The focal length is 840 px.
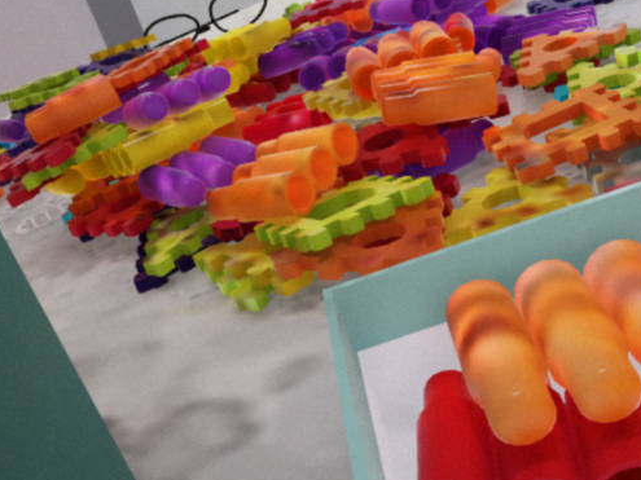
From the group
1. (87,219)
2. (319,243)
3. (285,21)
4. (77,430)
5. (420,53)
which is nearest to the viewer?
(77,430)

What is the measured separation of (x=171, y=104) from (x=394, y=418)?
0.22 m

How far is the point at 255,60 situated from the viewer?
522mm

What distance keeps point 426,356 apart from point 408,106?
135 millimetres

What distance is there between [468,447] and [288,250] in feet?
0.40

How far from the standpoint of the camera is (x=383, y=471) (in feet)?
0.49

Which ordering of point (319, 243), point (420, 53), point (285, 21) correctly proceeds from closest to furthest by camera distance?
point (319, 243)
point (420, 53)
point (285, 21)

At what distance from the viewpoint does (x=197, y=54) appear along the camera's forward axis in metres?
0.64

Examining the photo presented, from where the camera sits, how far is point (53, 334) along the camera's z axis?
16.7 centimetres

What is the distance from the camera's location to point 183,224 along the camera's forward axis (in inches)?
13.74

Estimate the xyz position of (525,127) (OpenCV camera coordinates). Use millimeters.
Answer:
(73, -40, 300)

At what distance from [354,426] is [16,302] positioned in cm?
6.7

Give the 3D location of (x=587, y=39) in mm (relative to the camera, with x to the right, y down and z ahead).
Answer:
(116, -87, 364)

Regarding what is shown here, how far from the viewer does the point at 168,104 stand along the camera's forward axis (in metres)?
0.37

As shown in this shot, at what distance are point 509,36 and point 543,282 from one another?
0.27 meters

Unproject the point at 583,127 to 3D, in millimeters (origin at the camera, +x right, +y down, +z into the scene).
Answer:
(91, -39, 291)

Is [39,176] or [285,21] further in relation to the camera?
[285,21]

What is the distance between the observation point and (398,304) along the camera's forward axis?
0.598ft

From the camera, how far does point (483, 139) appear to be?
0.31 metres

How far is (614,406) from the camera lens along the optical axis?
0.469ft

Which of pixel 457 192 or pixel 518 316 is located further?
pixel 457 192

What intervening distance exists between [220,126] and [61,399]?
0.29 meters

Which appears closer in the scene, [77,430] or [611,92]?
[77,430]
